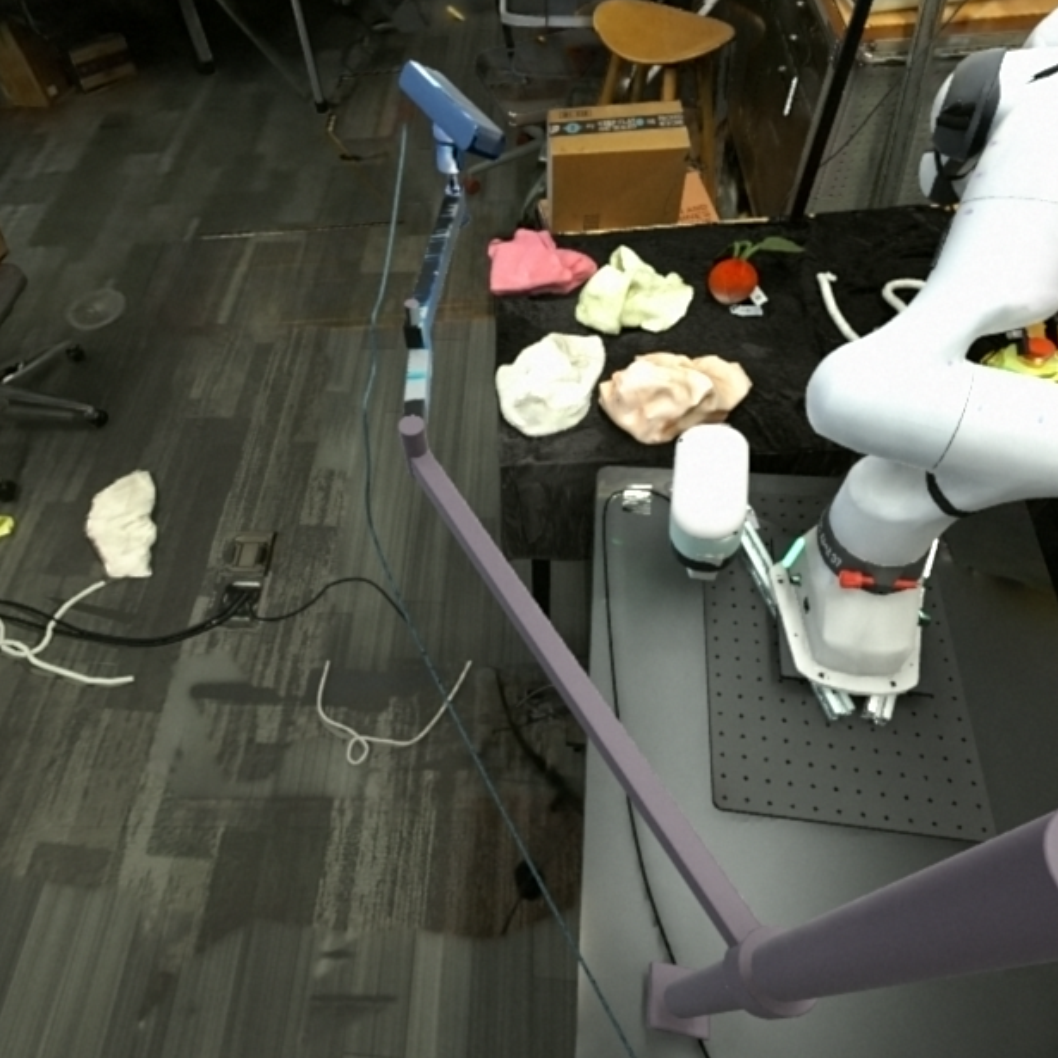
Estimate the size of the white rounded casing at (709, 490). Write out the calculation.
True size ≈ 20.2 cm
Edge pixels: (703, 579), (715, 425)
Size in the image = √((715 − 703)² + (579 − 425)²) = 154 px
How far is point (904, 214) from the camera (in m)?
1.529
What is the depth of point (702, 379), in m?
1.227
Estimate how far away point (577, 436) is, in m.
1.299
